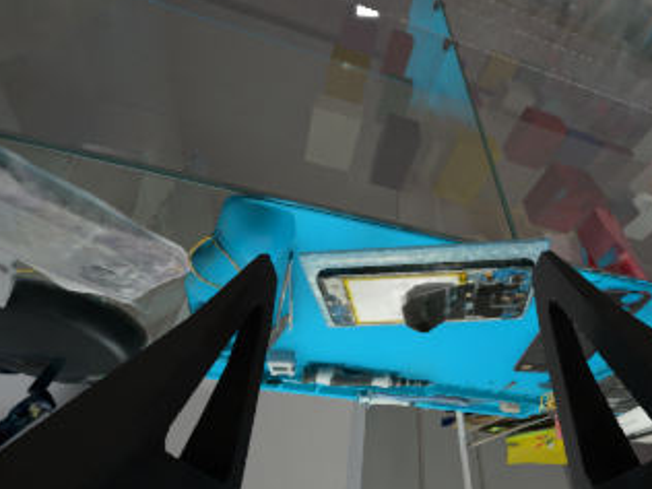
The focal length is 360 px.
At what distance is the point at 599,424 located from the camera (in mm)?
86

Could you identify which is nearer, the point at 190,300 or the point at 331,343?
the point at 190,300

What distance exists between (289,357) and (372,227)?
0.687 ft

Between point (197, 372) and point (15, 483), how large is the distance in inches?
1.17

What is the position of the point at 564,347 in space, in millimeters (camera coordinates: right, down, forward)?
(71, 30, 94)

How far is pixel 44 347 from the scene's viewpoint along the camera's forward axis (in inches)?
15.47

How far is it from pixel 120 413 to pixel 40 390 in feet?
1.271

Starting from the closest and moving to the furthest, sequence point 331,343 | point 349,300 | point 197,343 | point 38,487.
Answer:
1. point 38,487
2. point 197,343
3. point 349,300
4. point 331,343

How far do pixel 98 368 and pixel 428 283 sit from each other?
13.37 inches

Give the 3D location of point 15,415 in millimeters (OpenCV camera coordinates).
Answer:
(-251, 143, 371)

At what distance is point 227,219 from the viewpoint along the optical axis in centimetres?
25.4

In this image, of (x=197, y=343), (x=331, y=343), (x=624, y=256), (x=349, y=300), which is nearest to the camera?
(x=197, y=343)

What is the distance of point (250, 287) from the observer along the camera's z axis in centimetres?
11.0

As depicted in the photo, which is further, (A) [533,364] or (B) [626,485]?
(A) [533,364]

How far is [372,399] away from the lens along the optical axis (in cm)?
46.1

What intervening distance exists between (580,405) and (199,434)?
0.106 m

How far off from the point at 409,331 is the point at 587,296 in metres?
0.284

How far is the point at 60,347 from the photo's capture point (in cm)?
39.0

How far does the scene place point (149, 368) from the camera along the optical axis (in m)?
0.081

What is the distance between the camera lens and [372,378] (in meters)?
0.416

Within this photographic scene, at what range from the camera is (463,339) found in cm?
35.2

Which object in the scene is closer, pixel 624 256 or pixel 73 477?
pixel 73 477

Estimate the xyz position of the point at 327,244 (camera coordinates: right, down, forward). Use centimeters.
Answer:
(0.6, -0.1, 27.2)
